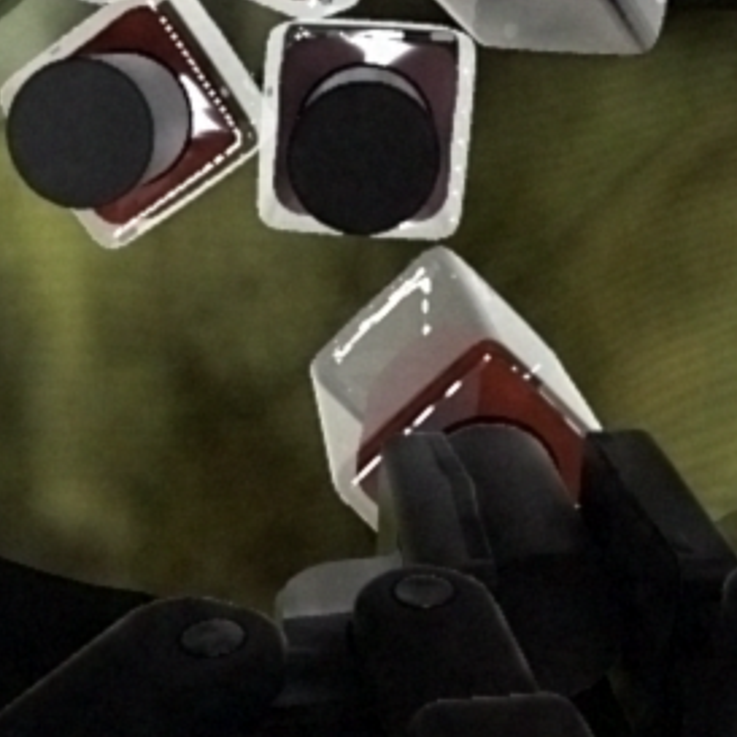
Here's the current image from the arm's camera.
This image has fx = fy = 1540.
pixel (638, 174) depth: 24 cm.
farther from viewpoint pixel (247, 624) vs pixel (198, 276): Pixel (198, 276).
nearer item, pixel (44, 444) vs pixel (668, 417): Pixel (668, 417).
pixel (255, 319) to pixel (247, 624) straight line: 13 cm.
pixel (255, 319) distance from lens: 25 cm.
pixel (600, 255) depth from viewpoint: 24 cm.
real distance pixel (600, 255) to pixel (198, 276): 6 cm.
